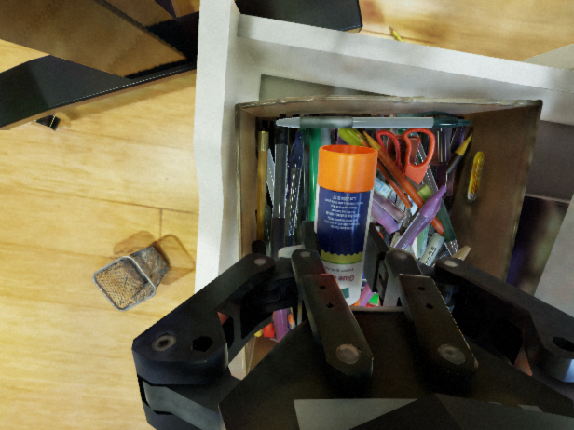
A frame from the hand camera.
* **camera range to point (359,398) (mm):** 67
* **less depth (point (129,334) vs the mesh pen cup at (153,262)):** mesh pen cup at (153,262)
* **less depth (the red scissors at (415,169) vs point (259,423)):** point (259,423)
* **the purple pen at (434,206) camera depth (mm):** 242
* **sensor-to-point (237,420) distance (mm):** 65
